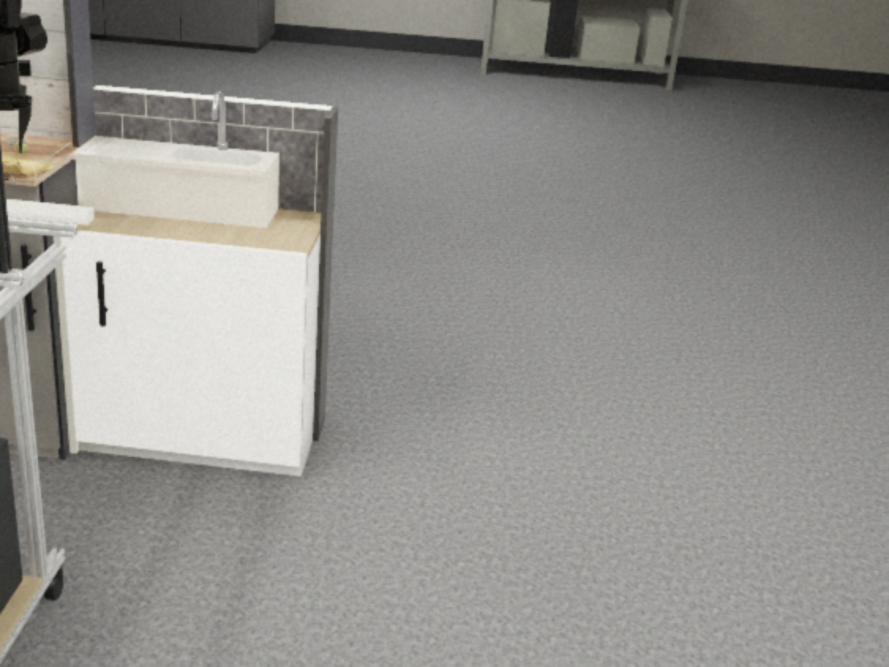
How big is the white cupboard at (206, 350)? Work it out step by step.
Actual size ~ 45.7 cm
Edges: (67, 336), (302, 360)
Apparent size = sqrt((302 - 67)**2 + (360 - 336)**2) = 236 px
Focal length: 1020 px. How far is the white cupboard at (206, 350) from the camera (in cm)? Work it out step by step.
Distance from the camera = focal length * actual size / apparent size = 1020 * 45.7 / 236 = 197.5 cm
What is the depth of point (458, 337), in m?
2.65
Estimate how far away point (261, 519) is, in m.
1.91
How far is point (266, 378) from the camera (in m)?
1.95
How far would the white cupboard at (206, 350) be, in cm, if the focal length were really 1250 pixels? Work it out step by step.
Distance from the camera = focal length * actual size / apparent size = 1250 * 45.7 / 236 = 242.1 cm
